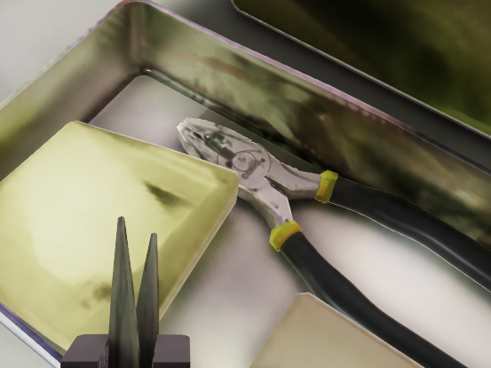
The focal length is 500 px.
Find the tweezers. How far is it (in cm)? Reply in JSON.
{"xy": [143, 324], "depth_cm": 12.4}
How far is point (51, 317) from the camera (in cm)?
17.4
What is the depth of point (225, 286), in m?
0.20
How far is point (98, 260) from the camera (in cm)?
18.1
